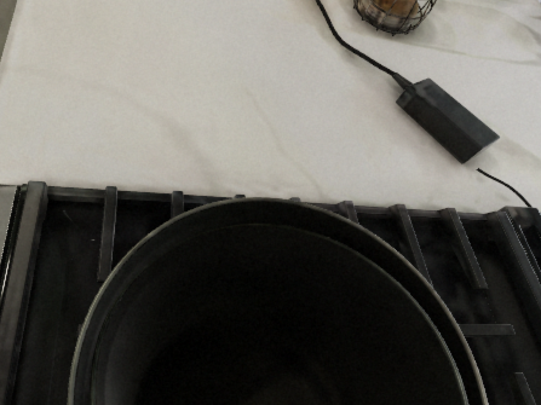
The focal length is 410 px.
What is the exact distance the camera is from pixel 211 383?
276 mm

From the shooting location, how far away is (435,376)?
0.210 m

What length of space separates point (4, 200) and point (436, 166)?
49.2cm

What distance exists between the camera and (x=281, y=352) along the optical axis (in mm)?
302

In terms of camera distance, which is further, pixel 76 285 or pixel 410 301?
pixel 76 285

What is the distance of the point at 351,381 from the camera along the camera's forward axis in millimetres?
273

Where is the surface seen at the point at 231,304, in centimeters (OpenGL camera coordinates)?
(-3.2, -7.4, -28.4)

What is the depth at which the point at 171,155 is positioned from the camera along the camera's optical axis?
42.2 centimetres

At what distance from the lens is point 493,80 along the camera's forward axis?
712mm

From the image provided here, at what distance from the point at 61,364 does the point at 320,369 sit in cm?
20.5

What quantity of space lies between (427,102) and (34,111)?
0.471 metres

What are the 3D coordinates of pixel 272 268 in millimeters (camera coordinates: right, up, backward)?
(-3, -45, -261)

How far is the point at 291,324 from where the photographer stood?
0.295 m

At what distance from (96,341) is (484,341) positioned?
41.5 cm

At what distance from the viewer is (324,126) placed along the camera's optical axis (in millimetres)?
526
